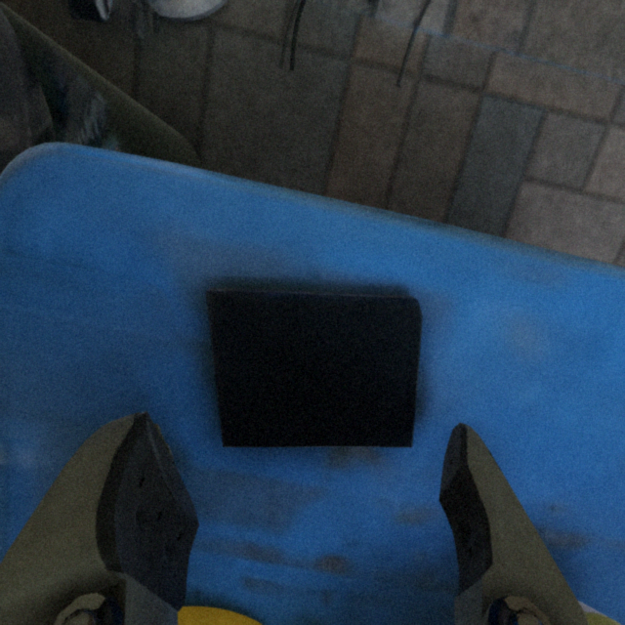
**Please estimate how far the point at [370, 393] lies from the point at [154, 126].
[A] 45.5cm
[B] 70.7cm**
A

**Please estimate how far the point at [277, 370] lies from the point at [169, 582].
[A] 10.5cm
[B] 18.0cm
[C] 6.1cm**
C

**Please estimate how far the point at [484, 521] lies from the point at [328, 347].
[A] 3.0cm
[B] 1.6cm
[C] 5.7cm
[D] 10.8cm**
C

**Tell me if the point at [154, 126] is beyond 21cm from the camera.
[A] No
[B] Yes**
B

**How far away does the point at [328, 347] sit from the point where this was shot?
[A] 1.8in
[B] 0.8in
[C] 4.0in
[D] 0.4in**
C

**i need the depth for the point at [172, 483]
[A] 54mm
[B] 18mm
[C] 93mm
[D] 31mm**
C

